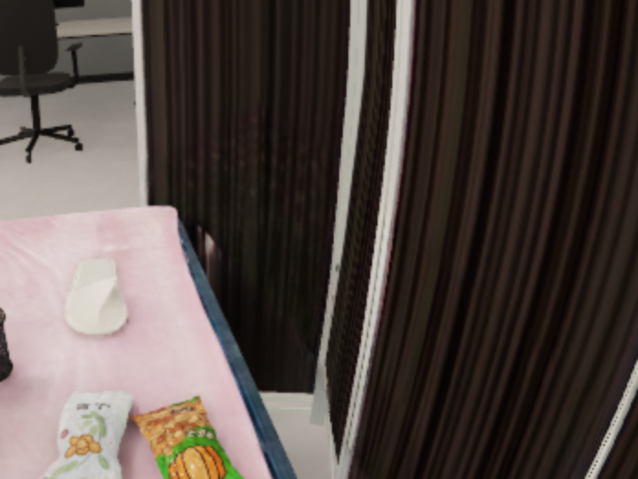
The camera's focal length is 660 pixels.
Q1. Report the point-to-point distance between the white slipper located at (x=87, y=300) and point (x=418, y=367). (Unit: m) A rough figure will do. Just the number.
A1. 0.6

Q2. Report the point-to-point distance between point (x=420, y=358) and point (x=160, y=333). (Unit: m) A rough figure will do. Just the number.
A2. 0.4

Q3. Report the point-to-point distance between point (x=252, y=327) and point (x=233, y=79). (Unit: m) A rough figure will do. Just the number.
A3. 0.7

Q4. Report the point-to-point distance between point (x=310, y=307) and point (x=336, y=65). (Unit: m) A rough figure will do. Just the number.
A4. 0.6

